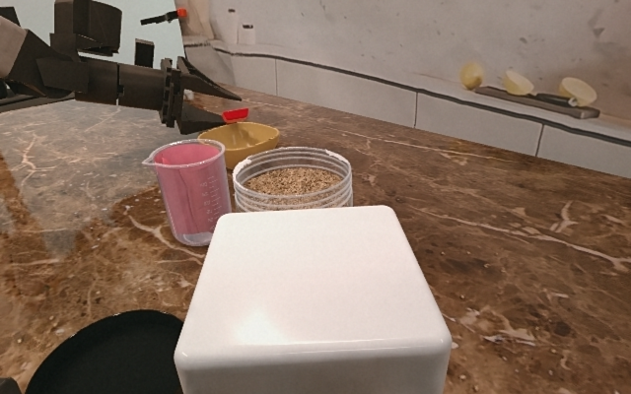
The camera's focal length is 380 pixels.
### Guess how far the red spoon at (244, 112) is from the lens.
about 439 mm

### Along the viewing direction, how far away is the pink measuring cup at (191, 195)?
about 306 mm

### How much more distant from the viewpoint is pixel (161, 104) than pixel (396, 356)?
about 445 mm

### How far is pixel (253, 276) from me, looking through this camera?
about 94 mm

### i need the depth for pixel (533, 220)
about 358 mm

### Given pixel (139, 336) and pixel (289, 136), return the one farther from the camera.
pixel (289, 136)

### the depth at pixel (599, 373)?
about 216 mm

